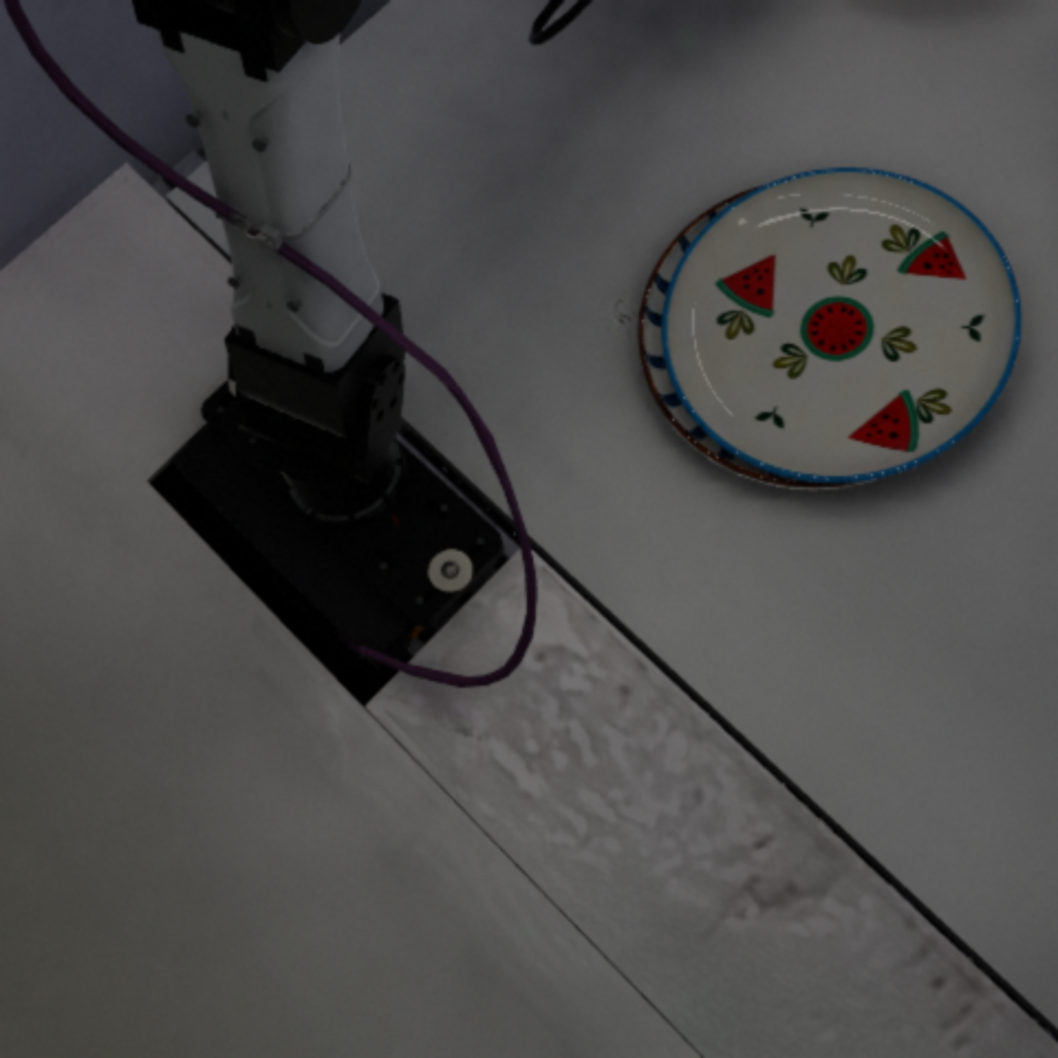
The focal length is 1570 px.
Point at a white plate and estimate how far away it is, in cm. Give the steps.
Location: (887, 318)
Edges: (661, 325), (1020, 325)
Apparent size = 1020 − 661 = 359 px
Actual size ≈ 20.2 cm
Distance from the camera = focal length × actual size / apparent size = 1570 × 20.2 / 359 = 88.3 cm
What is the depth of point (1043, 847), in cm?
81.2
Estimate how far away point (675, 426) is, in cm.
90.0
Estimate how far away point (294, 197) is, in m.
0.68
